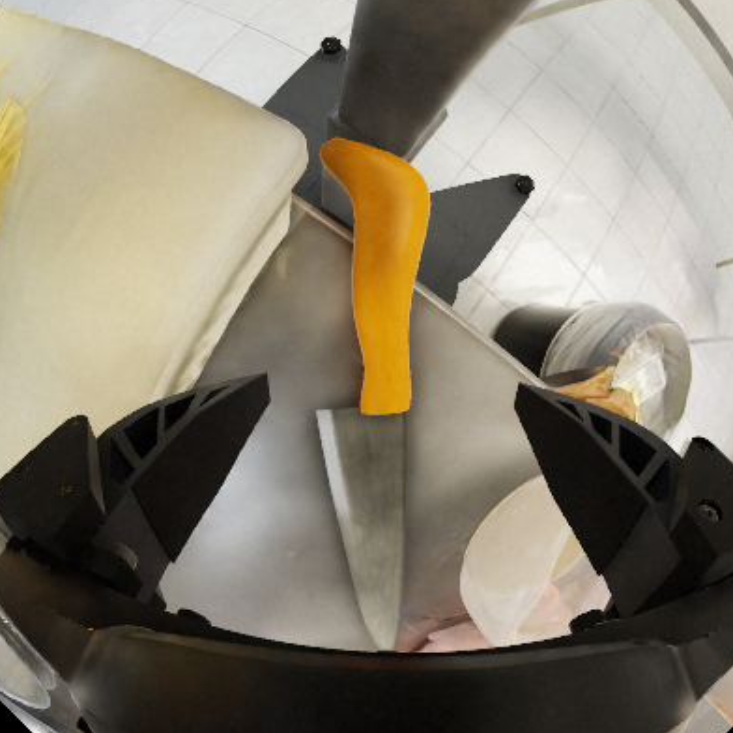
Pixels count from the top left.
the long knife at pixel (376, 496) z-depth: 195 mm
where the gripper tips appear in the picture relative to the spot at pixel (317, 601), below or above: above
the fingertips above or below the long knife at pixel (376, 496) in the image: above
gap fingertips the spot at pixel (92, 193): 168 mm
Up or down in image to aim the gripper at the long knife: down
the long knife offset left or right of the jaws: left by 7 mm
